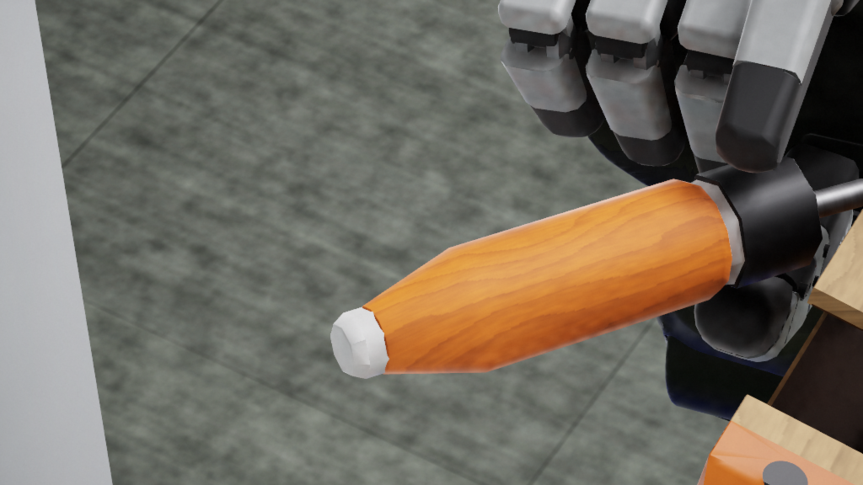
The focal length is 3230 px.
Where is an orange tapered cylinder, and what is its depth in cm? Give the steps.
Position in the image: (493, 312)
Edges: (333, 351), (817, 202)
Apparent span = √((817 − 333)² + (351 − 202)²) = 506 px
Real span ≈ 11.1 cm
Depth = focal length × real span / apparent span = 3230 × 11.1 / 506 = 70.9 cm
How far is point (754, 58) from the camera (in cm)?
67.6
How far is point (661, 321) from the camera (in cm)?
88.6
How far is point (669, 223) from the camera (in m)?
0.673
